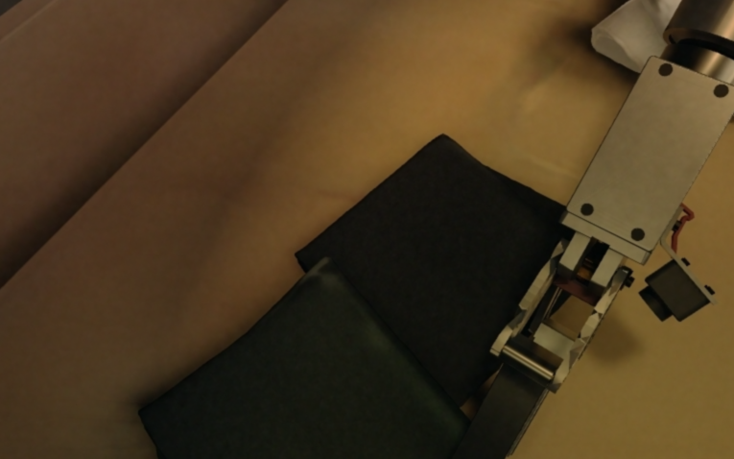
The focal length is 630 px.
Looking at this photo, what's the depth of the folded white towel at (611, 37) (mm)?
Answer:
497
Range to the point at (424, 317) (mm)?
Answer:
388
What's the distance to the point at (318, 53) from the camera position (mm)?
Answer:
557
So how far away from us is the point at (712, 399) in this picture (mm)?
Answer:
364
What distance separates the point at (556, 147) from the camera (mm)?
Answer:
476
If I'm looking through this camera, how far away is the point at (14, 197) (mm)?
Answer:
522
